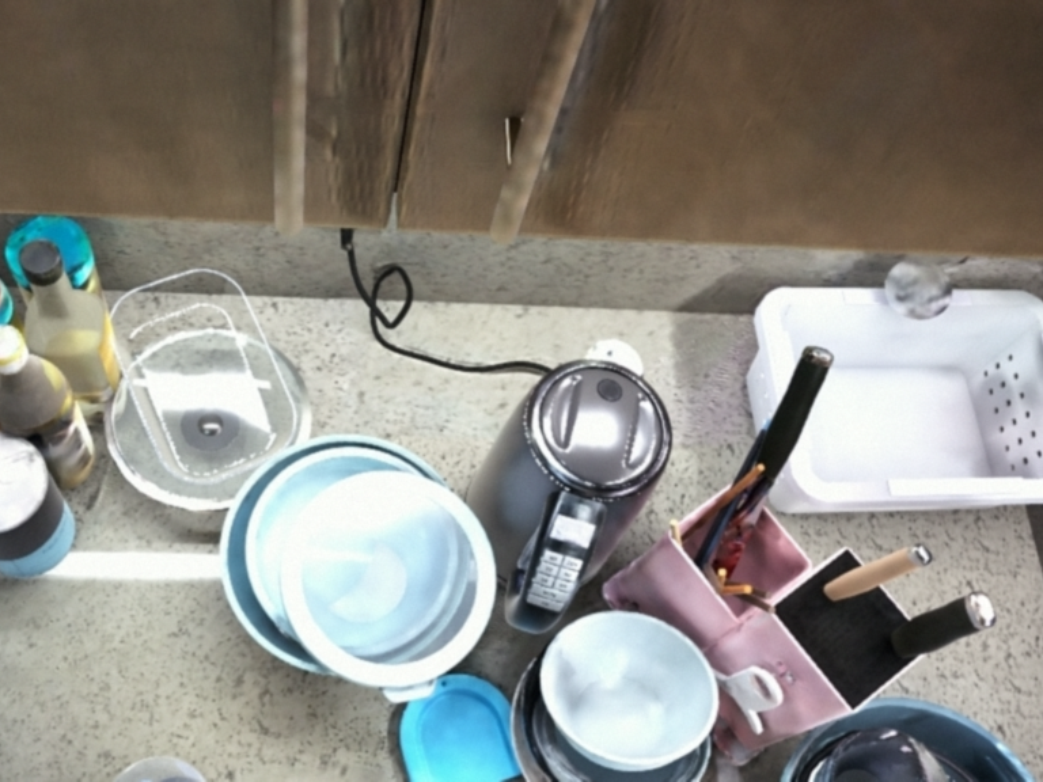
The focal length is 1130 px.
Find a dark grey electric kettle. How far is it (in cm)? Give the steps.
Pixel: (547, 512)
Edges: (498, 435), (629, 526)
Apparent size = sqrt((629 - 498)**2 + (526 - 435)**2) = 160 px
True size ~ 13.5 cm
Distance from the camera = focal length * true size / apparent size = 1130 * 13.5 / 160 = 95.3 cm
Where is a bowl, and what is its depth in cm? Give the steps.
Pixel: (640, 709)
Edges: (586, 615), (671, 761)
Apparent size = sqrt((671 - 586)**2 + (761 - 615)**2) = 169 px
True size ~ 14.9 cm
Distance from the camera = focal length * true size / apparent size = 1130 * 14.9 / 169 = 99.6 cm
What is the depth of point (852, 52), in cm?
45.0
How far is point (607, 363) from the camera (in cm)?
93.9
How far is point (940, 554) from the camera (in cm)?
117.9
